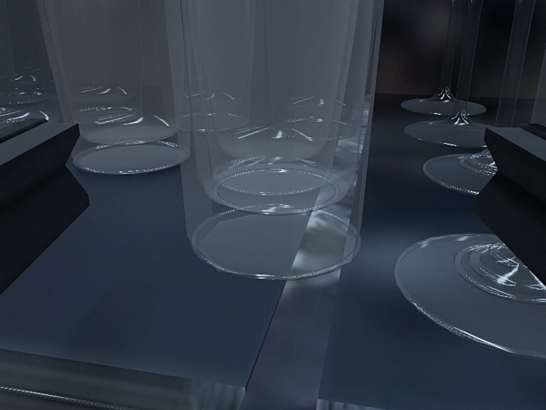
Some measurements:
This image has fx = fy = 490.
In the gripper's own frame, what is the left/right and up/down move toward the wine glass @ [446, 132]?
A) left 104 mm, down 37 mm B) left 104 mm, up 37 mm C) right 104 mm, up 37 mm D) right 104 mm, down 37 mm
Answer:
D)
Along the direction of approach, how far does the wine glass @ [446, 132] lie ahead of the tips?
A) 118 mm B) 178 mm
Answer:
B)
